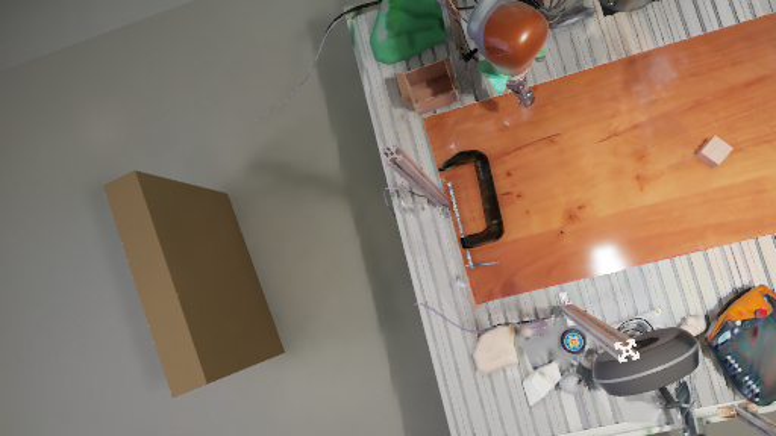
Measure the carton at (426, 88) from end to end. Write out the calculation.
True size ≈ 16.5 cm
Opposite edges: (401, 96), (455, 79)
Size in the image = √((455 - 401)² + (96 - 79)²) = 57 px
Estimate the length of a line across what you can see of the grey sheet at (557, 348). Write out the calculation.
True size ≈ 11.3 cm
Opposite edges: (548, 333), (569, 367)
Size in the image = √((569 - 548)² + (367 - 333)²) = 40 px
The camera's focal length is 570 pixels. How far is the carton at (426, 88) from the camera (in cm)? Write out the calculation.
Depth = focal length · true size / size in the image = 570 · 16.5 / 57 = 165.0 cm
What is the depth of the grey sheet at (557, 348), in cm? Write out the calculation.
Depth = focal length · true size / size in the image = 570 · 11.3 / 40 = 161.0 cm
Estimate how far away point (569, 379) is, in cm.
160.1
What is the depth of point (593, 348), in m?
1.63
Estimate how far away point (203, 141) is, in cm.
278.2
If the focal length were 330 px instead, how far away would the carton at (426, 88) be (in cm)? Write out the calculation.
Depth = focal length · true size / size in the image = 330 · 16.5 / 57 = 95.5 cm
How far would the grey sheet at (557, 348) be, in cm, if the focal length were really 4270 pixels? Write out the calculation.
Depth = focal length · true size / size in the image = 4270 · 11.3 / 40 = 1206.3 cm
